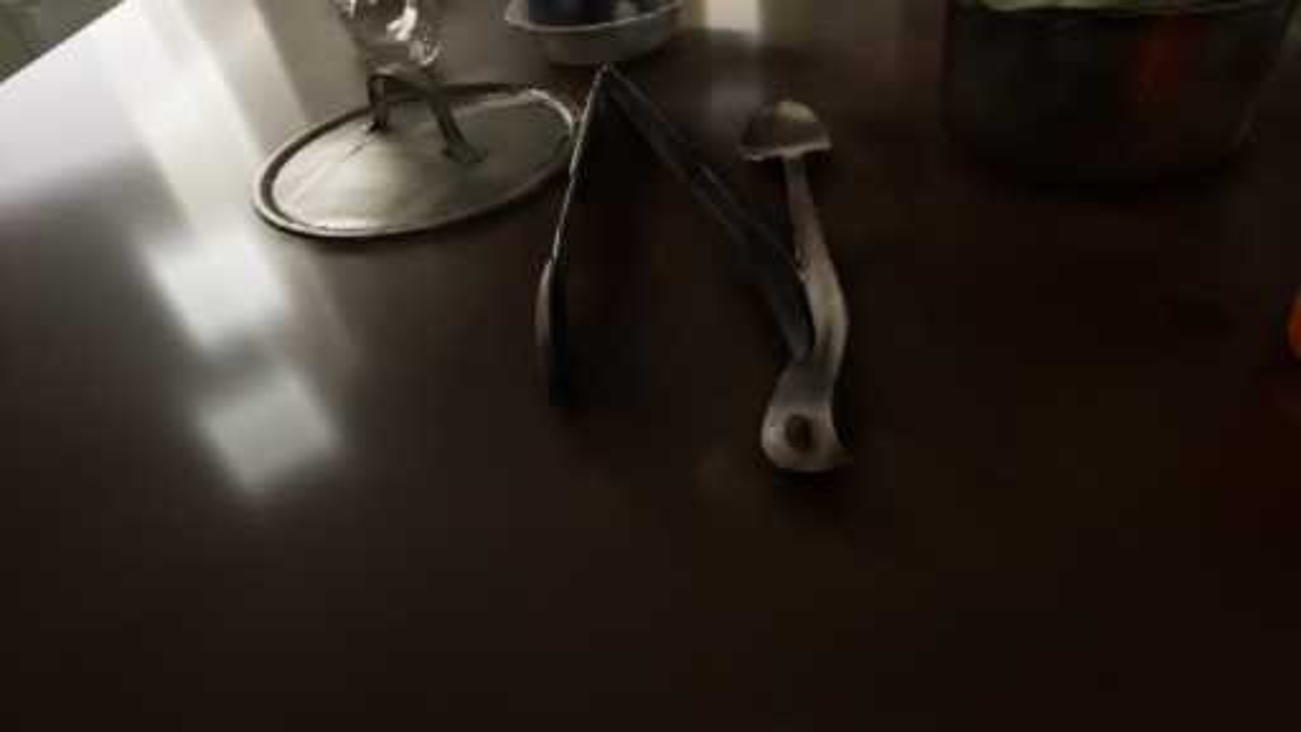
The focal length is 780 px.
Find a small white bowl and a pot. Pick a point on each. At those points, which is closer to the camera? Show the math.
Small white bowl: pixel (575, 39), depth: about 51.8 cm
Pot: pixel (1007, 92), depth: about 33.7 cm
Compare the depths: 33.7 < 51.8
Closer to the camera: pot
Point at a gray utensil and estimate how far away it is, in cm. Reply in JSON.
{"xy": [786, 133], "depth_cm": 41.7}
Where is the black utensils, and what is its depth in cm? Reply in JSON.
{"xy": [801, 336], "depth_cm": 27.3}
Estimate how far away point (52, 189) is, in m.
0.492
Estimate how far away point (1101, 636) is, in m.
0.190
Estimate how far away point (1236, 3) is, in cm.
28.0
